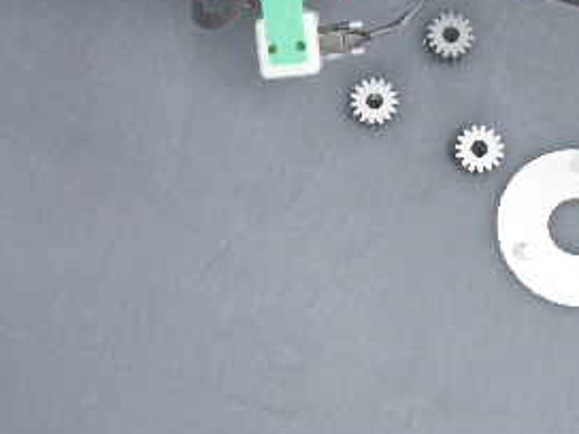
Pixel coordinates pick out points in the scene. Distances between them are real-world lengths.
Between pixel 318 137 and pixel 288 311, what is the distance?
0.529 feet

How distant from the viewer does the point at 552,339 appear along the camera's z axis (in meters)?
0.69

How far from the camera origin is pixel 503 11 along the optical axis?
0.72 meters

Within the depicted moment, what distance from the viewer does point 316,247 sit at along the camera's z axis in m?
0.71

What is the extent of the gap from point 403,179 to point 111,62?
0.29 m

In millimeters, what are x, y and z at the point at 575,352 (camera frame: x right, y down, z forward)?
(249, 117, 691)

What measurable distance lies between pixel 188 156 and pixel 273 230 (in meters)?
0.10

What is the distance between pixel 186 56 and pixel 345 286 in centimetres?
26.1

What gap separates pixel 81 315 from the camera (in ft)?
2.32

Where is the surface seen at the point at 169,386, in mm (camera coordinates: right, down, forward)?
(-107, 150, 699)

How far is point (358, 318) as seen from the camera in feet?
2.29

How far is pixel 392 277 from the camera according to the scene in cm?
70.2

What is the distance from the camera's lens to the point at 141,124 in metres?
0.72

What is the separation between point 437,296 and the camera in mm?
699
